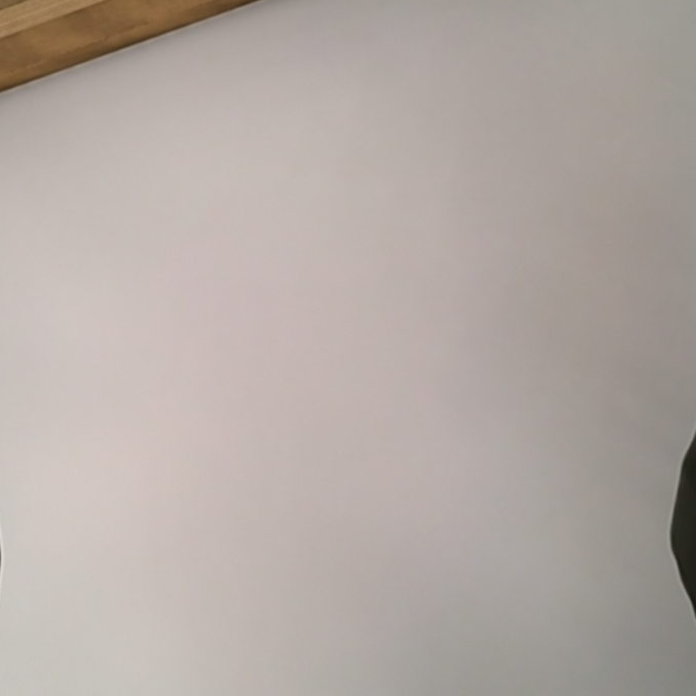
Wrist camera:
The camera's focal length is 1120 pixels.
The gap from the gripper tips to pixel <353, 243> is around 187 mm.
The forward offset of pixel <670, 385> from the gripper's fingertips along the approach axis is 138 mm.
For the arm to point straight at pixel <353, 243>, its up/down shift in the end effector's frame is 56 mm down.
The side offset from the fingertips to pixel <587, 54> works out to 82 mm right.
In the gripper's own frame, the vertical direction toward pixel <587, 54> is down.
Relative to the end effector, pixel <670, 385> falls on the right.
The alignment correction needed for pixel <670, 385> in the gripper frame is 93 mm right and 75 mm down.
